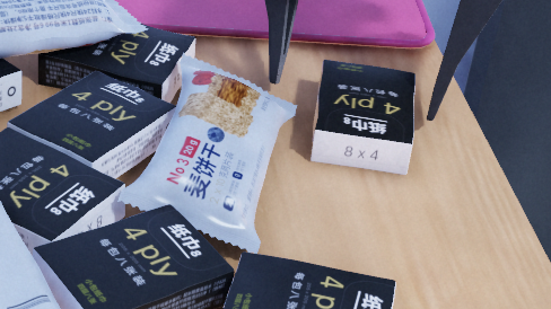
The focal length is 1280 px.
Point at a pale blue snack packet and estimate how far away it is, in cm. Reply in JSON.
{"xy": [236, 143], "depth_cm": 56.1}
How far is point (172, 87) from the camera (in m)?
0.621
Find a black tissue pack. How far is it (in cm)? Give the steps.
Pixel: (373, 105)
Edge pixels: (315, 109), (414, 124)
Apparent size = √((414 - 315)² + (124 - 109)²) = 100 px
True size ≈ 4.8 cm
Depth = focal length × true size / apparent size = 1280 × 4.8 / 100 = 61.4 cm
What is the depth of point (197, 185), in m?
0.533
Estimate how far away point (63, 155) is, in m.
0.541
